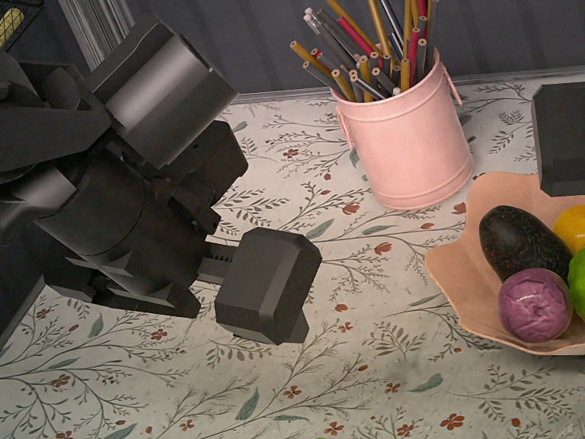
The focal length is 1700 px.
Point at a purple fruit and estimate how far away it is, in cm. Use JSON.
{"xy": [538, 296], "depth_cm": 118.7}
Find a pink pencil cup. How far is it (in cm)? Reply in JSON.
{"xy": [418, 129], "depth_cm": 141.1}
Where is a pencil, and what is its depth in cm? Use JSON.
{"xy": [386, 6], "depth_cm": 144.6}
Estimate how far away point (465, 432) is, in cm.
122.0
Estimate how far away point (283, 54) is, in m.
1.706
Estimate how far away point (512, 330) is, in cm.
119.9
